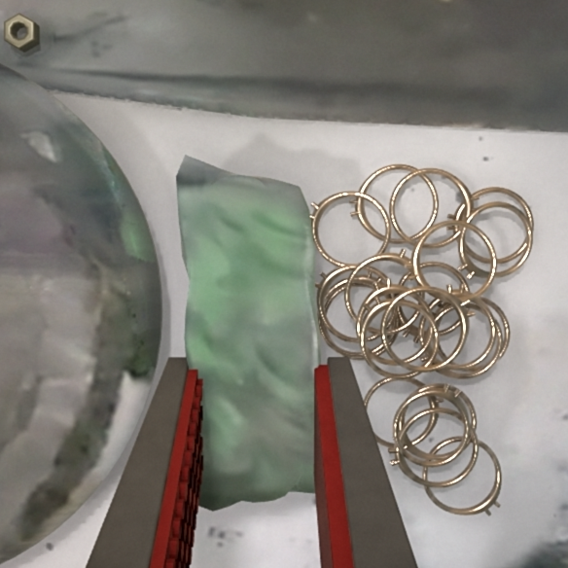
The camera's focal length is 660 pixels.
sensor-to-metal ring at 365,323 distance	5.9 inches.
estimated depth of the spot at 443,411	6.3 inches.
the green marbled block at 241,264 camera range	5.5 inches.
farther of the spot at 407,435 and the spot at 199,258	The spot at 407,435.
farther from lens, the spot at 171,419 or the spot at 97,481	The spot at 97,481.
